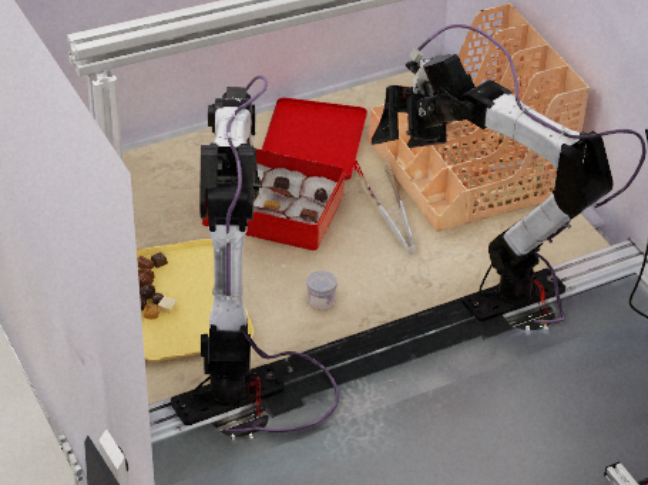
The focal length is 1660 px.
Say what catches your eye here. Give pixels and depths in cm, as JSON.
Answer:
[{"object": "red box", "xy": [291, 236], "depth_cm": 330.0}]

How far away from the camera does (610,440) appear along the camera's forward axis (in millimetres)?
2934

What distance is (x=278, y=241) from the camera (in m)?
3.317

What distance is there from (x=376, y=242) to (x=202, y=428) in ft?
1.993

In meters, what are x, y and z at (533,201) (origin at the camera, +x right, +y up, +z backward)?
(0.432, 0.085, -3.425)

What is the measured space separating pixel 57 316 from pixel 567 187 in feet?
2.971

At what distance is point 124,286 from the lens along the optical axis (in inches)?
86.66

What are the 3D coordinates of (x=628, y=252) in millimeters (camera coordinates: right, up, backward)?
(611, -20, -3321)

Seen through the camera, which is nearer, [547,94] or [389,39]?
[547,94]

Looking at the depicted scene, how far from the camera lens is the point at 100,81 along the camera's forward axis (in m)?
2.103

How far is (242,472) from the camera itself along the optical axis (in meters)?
2.858

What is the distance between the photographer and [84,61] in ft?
6.866

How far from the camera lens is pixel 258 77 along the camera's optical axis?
3.137 metres

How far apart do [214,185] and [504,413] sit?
0.670m

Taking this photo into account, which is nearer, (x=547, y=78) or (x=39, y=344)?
(x=39, y=344)

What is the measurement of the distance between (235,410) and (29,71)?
0.868 meters

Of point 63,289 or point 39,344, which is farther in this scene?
point 39,344

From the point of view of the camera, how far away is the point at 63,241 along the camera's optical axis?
8.071ft
